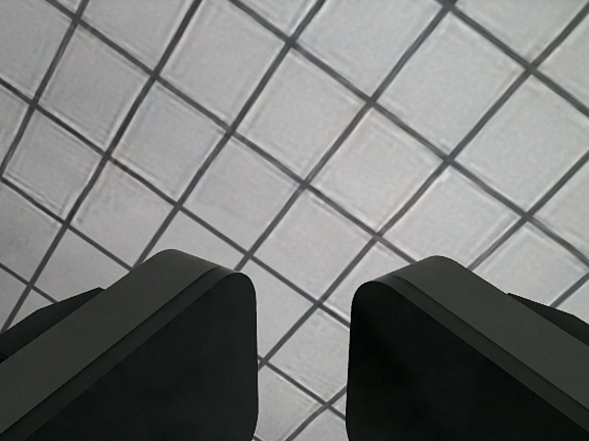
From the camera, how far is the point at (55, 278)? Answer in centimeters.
39.8 cm
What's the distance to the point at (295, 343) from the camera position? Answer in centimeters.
38.2 cm
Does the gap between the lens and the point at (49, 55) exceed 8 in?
yes
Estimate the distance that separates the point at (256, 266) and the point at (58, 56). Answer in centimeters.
12.5 cm
